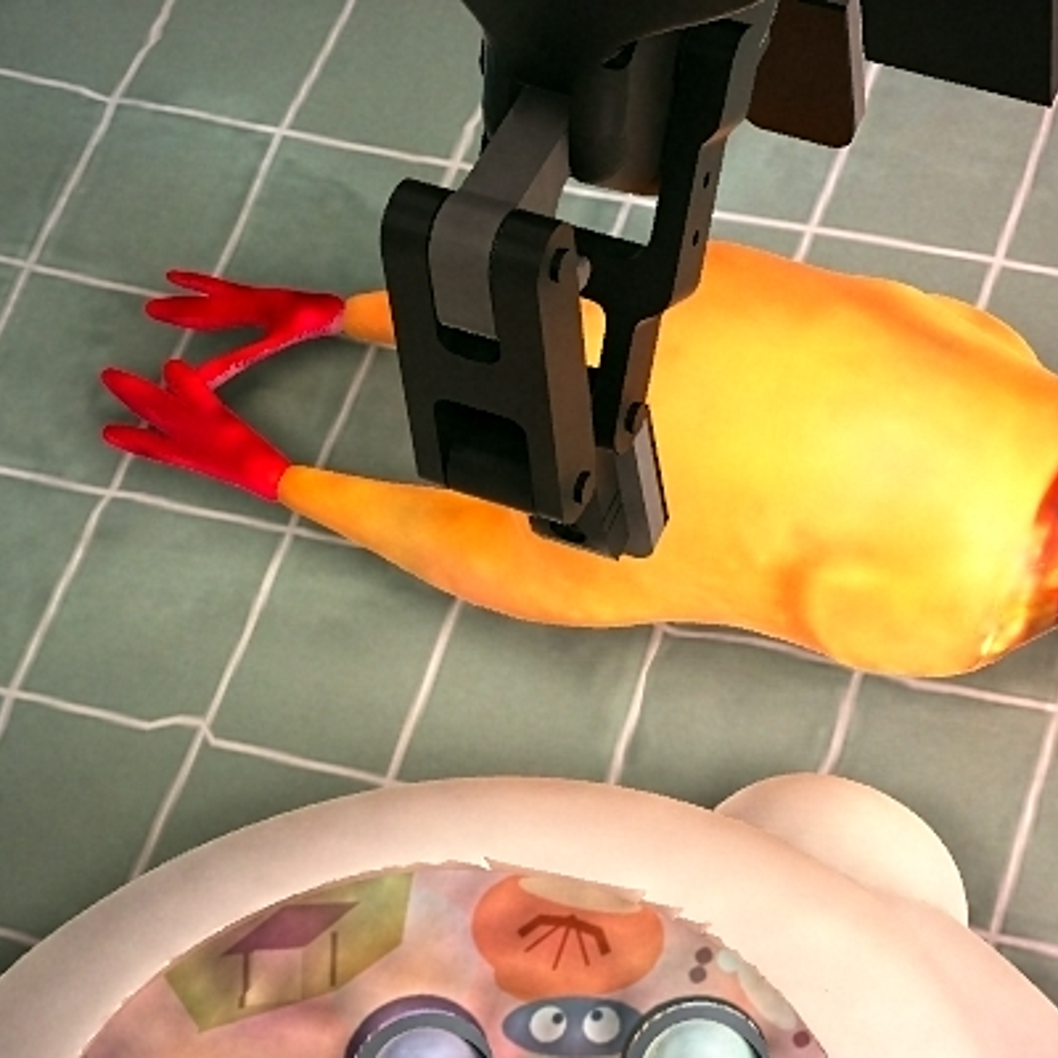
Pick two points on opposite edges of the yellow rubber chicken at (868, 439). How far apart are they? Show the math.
Physical size: about 7.0 cm
Edge pixels: (836, 661), (892, 280)
Size in pixels = sqrt((892 - 836)^2 + (661 - 280)^2) = 385 px
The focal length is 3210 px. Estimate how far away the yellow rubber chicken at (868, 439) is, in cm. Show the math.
Depth = focal length * physical size / size in pixels = 3210 * 7.0 / 385 = 58.4 cm
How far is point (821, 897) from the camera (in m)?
0.54
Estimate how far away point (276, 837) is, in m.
0.55
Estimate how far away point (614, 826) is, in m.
0.54
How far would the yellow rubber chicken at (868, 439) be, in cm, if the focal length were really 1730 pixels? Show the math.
Depth = focal length * physical size / size in pixels = 1730 * 7.0 / 385 = 31.5 cm
